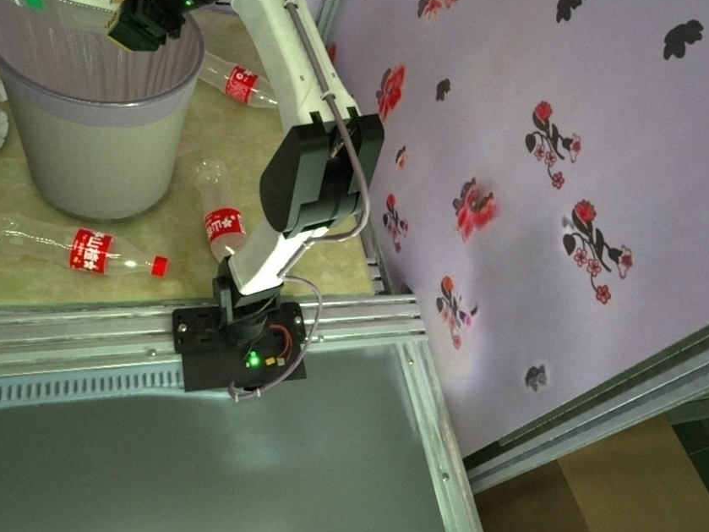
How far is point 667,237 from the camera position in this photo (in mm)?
580

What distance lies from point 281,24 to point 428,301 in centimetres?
58.1

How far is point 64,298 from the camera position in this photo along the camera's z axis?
2.722ft

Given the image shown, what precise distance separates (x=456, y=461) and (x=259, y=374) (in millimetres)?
332

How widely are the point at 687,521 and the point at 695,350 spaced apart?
1.732 feet

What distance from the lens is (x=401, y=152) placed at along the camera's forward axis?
107.8cm

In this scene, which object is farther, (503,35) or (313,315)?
(313,315)

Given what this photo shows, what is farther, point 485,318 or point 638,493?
point 638,493

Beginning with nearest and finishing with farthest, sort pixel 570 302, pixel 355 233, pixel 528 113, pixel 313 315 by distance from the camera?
pixel 355 233 → pixel 570 302 → pixel 528 113 → pixel 313 315

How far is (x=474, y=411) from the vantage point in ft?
2.887

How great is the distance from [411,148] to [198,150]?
1.268 ft

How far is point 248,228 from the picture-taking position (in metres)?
0.998

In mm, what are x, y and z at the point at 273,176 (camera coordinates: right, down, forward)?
(-77, -85, 553)

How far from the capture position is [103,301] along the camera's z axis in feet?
2.782

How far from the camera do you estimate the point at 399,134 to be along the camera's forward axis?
1085 millimetres

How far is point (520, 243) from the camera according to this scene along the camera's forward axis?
78.3cm

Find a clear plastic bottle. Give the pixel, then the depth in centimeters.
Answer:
(228, 222), 92.0 centimeters

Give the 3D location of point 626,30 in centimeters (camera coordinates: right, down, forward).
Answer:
(28.8, -24.9, 62.1)

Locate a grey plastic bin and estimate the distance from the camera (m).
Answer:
(55, 150), 0.762 m
